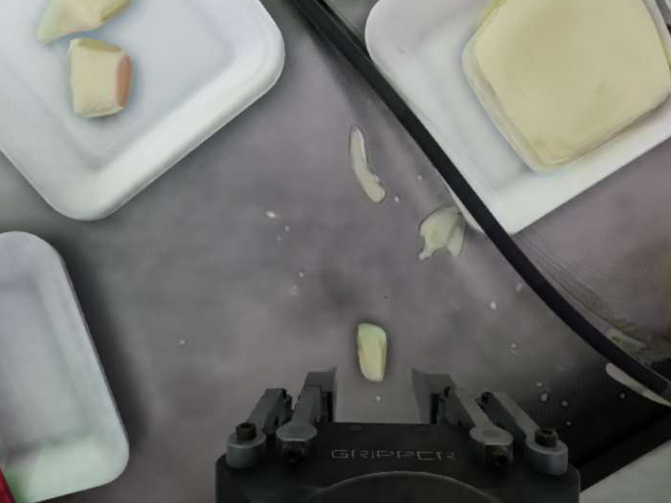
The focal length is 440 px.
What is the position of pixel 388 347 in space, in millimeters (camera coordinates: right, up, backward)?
(33, -60, -272)

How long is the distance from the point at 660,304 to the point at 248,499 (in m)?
0.29

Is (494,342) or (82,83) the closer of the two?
(82,83)

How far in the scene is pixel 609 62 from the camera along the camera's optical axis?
22.9cm

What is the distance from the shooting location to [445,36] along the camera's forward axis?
242 mm

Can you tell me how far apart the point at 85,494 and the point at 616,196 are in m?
0.38

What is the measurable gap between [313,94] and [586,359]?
23.9 centimetres

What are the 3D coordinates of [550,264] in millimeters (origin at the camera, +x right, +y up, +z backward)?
(134, -8, -268)

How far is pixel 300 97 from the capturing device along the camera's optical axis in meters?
0.25

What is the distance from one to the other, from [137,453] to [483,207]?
0.26m

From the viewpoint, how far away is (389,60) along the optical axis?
232mm

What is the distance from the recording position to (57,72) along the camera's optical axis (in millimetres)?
236

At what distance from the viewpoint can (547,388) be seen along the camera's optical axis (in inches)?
11.05

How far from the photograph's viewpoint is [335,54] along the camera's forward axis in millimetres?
245

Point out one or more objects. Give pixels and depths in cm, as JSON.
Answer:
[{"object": "square cheese scrap", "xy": [91, 64], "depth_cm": 22.9}, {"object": "black power cord", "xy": [390, 100], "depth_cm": 22.1}, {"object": "small cheese scrap", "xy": [374, 334], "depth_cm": 26.3}, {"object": "cheese portion", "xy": [562, 38], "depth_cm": 22.8}]

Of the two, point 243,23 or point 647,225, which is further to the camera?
point 647,225

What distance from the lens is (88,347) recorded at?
9.47 inches
